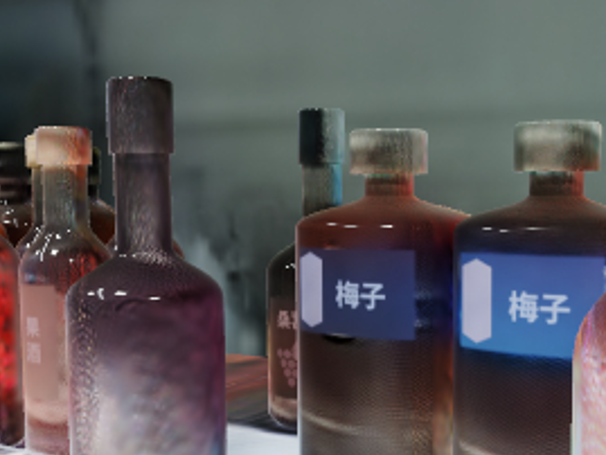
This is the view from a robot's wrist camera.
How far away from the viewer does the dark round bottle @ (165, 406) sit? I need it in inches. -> about 14.3 in
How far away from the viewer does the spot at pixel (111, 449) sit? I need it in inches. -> about 14.3 in
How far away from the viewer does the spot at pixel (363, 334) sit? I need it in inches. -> about 15.4 in
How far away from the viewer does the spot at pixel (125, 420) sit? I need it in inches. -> about 14.3 in
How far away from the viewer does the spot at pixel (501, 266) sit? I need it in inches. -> about 13.7 in
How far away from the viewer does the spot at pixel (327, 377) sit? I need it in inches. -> about 15.9 in
